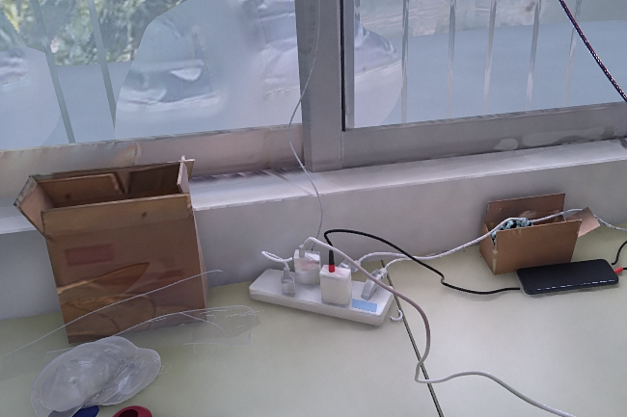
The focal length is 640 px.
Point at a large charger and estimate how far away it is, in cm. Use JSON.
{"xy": [338, 293], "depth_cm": 92.1}
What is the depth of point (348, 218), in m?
1.000
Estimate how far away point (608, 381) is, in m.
0.839
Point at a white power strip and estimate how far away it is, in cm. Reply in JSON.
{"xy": [357, 310], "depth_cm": 92.2}
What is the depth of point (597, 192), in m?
1.101
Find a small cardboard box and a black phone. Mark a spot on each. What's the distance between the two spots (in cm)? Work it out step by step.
Small cardboard box: at (560, 241), depth ≈ 101.9 cm
Black phone: at (601, 270), depth ≈ 102.3 cm
Difference in the image plane ≈ 8.1 cm
Depth difference = 102.3 - 101.9 = 0.4 cm
Total distance = sqrt(difference in the image plane^2 + depth difference^2) = sqrt(8.1^2 + 0.4^2) = 8.1 cm
